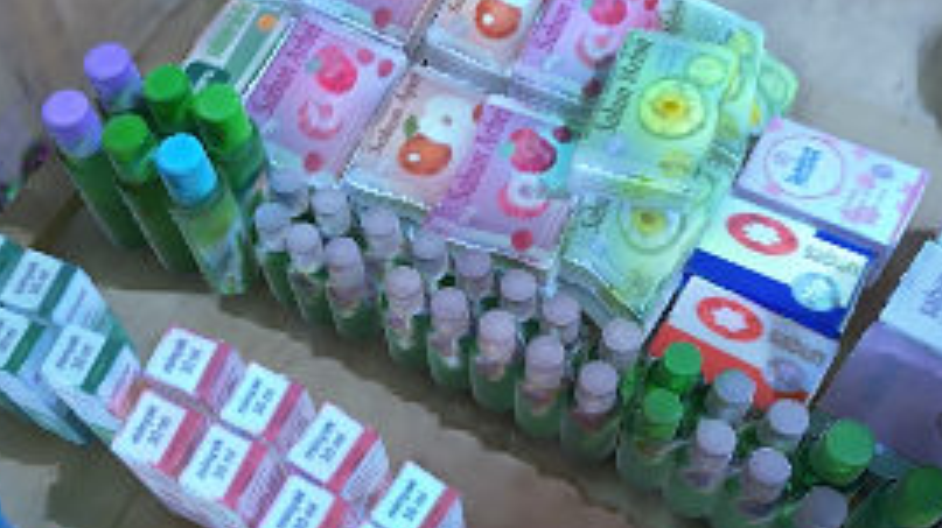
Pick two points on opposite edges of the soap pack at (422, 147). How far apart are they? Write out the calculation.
Real size ≈ 5.0 cm
Edge pixels: (376, 122), (458, 168)
Size in the image = √((458 - 376)² + (168 - 122)²) = 94 px
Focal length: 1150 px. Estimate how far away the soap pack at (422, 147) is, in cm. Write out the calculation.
Depth = focal length × real size / size in the image = 1150 × 5.0 / 94 = 61.2 cm
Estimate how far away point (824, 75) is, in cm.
62.8
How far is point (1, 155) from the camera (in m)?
0.646
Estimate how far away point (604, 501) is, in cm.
54.0
